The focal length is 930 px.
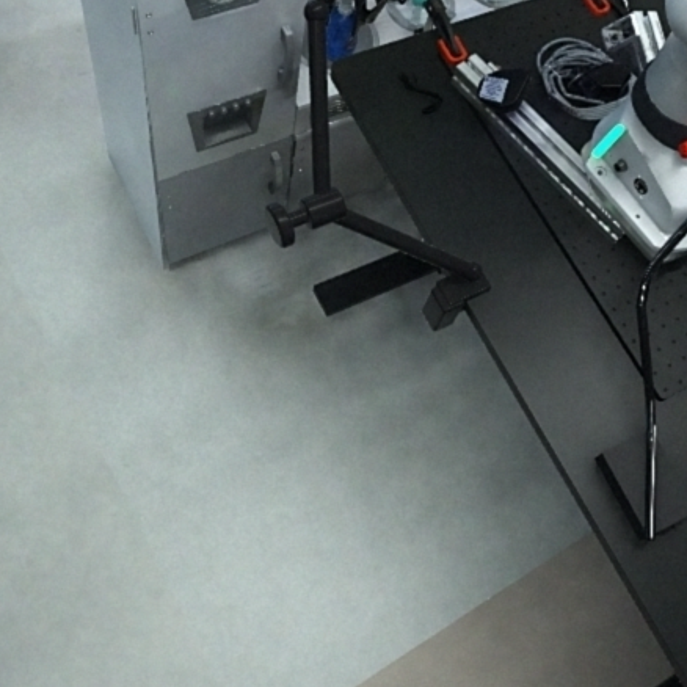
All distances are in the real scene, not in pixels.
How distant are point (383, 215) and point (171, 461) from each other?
0.69m

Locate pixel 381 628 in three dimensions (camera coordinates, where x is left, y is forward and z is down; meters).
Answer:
(-0.073, 1.726, 0.520)

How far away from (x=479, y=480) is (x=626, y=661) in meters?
0.43

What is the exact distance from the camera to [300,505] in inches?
70.51

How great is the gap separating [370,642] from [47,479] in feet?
2.16

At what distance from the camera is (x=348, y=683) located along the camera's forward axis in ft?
5.53

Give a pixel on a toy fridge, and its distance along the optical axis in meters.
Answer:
[226, 105], 1.486 meters

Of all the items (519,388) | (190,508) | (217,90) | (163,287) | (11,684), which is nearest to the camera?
(519,388)

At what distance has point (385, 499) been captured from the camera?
1812 mm

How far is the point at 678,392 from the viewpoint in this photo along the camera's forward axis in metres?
1.20

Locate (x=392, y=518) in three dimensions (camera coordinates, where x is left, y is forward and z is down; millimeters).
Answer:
(-97, 1801, 335)

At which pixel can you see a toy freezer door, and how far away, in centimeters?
(201, 207), 174.7 centimeters

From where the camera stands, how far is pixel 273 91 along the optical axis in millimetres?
1513

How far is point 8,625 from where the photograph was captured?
5.465 ft

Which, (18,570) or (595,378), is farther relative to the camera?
(18,570)

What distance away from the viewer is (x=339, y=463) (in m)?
1.83

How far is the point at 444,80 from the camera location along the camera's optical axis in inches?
52.39

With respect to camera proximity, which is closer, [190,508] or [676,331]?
[676,331]

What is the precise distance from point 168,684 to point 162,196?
0.84 meters
